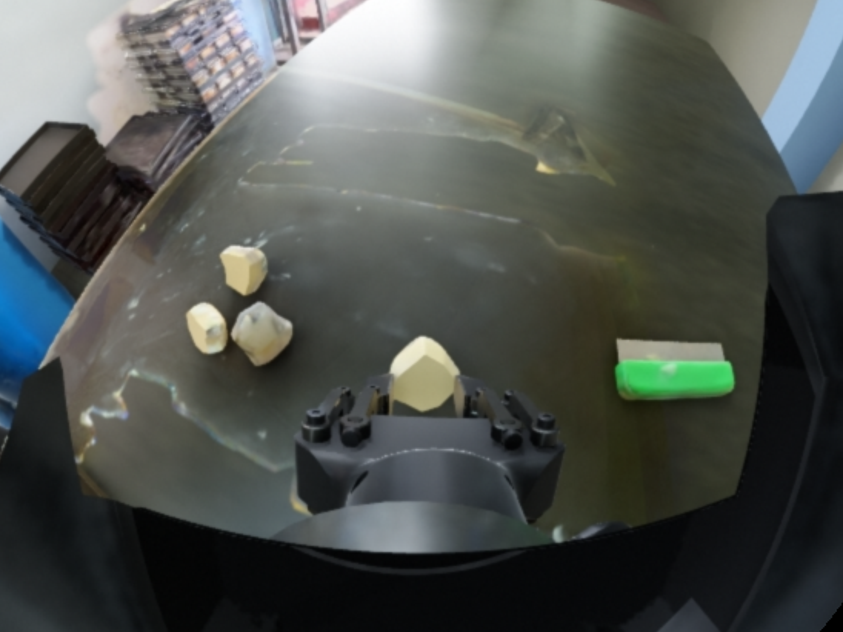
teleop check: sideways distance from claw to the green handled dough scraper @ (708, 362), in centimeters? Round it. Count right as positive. 26
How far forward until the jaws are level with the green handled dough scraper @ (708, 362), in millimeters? 39
